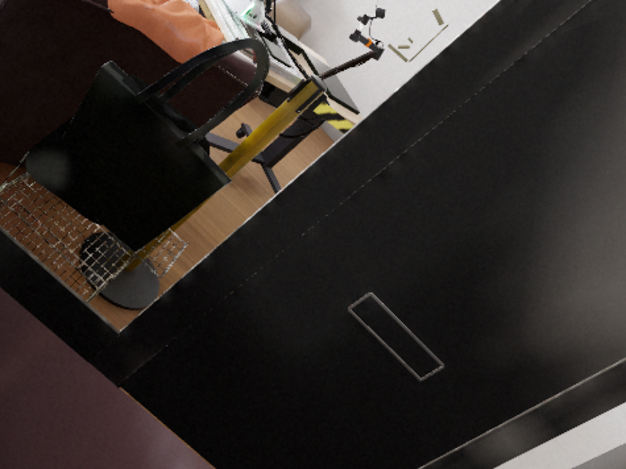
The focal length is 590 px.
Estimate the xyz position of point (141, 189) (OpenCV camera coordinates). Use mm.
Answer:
(-461, -122, 1561)

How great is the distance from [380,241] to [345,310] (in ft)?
0.753

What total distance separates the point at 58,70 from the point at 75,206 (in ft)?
1.382

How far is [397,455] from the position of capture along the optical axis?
1.821 metres

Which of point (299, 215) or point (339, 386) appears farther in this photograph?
point (339, 386)

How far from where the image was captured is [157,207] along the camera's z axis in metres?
1.583

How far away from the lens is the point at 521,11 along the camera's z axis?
48.65 inches

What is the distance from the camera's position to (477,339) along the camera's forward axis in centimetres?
160.3

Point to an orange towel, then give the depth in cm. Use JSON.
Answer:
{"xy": [160, 3], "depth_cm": 167.0}

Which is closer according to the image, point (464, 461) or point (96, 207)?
point (96, 207)

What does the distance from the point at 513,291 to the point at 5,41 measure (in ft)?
4.877

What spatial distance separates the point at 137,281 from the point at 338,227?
0.990 m

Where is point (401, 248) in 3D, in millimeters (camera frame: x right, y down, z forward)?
(224, 35, 1514)

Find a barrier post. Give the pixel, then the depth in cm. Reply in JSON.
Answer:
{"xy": [237, 160], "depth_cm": 189.3}

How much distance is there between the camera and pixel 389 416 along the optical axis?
5.774ft

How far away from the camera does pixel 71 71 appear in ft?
5.618

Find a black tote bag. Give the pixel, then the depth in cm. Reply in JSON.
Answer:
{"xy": [141, 183], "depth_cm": 155.3}

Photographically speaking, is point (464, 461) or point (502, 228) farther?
point (464, 461)

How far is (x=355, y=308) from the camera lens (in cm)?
161.2

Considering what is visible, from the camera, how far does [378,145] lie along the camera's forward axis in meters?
1.402
